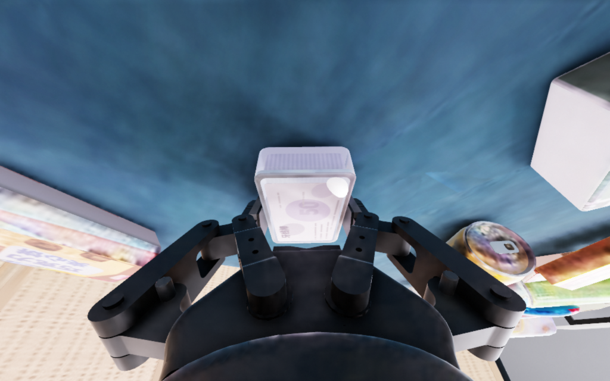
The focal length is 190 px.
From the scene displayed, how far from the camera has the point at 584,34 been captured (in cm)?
8.3

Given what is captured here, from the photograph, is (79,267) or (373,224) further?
(79,267)

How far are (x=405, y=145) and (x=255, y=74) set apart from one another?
0.100 metres

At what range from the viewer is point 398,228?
102mm

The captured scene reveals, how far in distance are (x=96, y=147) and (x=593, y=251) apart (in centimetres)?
48.3

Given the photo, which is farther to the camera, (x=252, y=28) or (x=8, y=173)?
(x=8, y=173)

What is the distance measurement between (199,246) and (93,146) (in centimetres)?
10.2

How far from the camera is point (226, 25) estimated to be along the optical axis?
7.7cm

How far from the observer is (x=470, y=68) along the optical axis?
92mm

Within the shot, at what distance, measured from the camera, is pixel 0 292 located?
56.2 cm

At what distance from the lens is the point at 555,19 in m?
0.079

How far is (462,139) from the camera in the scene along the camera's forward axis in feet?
0.404

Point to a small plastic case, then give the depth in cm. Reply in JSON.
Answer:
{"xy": [283, 186], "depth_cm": 11.1}

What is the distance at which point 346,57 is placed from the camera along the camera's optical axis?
0.087 m

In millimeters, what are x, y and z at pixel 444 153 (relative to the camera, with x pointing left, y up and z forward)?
(-96, 25, 132)

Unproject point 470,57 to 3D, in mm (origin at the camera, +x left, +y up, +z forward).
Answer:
(-76, 61, 88)

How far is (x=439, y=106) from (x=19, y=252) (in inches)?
11.74

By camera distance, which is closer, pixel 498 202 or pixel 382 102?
pixel 382 102
